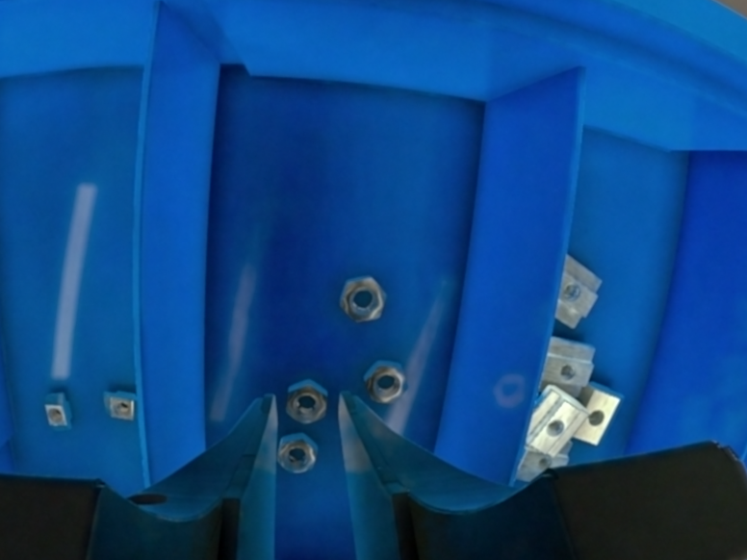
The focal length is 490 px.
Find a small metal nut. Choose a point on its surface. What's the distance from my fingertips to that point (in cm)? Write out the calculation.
Where the fingertips would meet: pixel (308, 391), depth ≈ 13.7 cm
Small metal nut: pixel (321, 392), depth ≈ 15.3 cm
Ahead = object depth − fingertip depth = 15.3 − 13.7 = 1.6 cm
Right of the fingertips ≈ 0.3 cm
Down from the fingertips ≈ 0.2 cm
Total distance = √(ahead² + right² + down²) = √(1.6² + 0.3² + 0.2²) = 1.6 cm
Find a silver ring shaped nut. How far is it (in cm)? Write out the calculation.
Location: (397, 393)
Opposite edges: (378, 360), (392, 402)
Size in pixels = √((392 − 378)² + (402 − 360)²) = 44 px
Actual size ≈ 1.4 cm
Distance from the camera = focal length × actual size ÷ size in pixels = 490 × 1.4 ÷ 44 = 15.6 cm
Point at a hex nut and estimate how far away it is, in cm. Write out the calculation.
Location: (352, 288)
Opposite edges: (346, 282), (380, 316)
Size in pixels = √((380 − 346)² + (316 − 282)²) = 48 px
Actual size ≈ 1.4 cm
Distance from the camera = focal length × actual size ÷ size in pixels = 490 × 1.4 ÷ 48 = 14.3 cm
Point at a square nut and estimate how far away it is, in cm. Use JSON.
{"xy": [555, 413], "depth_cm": 14.6}
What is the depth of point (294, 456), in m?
0.166
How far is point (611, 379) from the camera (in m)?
0.163
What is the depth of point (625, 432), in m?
0.171
